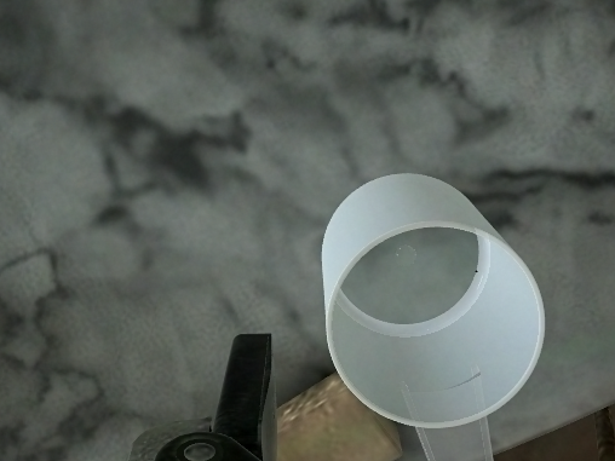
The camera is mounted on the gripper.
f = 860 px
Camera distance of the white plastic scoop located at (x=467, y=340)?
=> Roughly 217 millimeters from the viewpoint.
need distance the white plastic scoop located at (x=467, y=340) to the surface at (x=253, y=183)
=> roughly 68 millimeters
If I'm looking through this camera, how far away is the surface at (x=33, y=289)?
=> Roughly 229 millimeters.
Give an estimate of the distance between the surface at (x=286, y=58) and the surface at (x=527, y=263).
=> They're about 84 millimeters apart.
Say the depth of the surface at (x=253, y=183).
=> About 221 millimeters.
